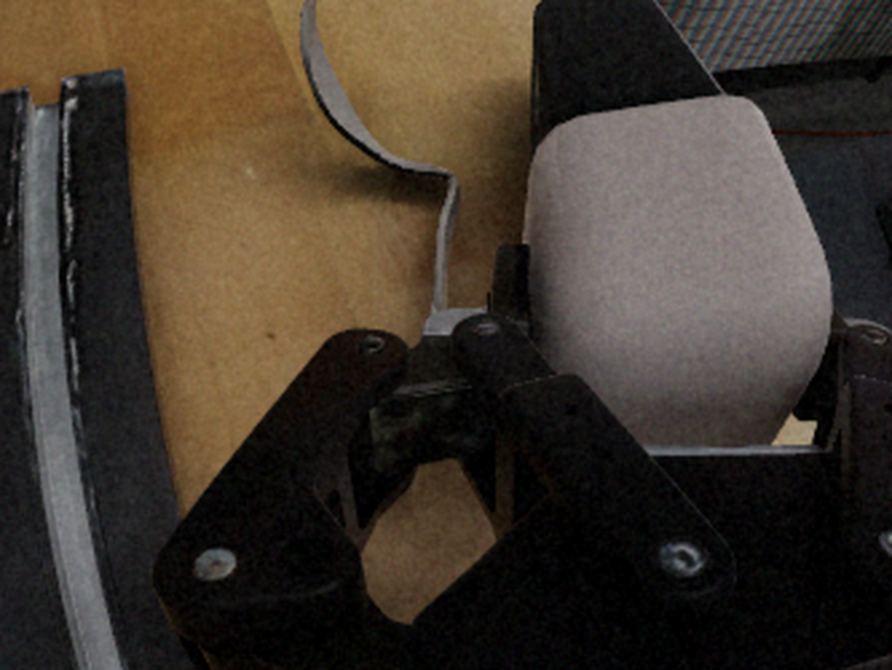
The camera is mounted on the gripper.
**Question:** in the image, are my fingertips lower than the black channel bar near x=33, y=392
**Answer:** no

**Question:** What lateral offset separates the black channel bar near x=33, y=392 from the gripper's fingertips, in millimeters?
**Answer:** left: 178 mm

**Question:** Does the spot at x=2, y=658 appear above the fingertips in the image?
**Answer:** no

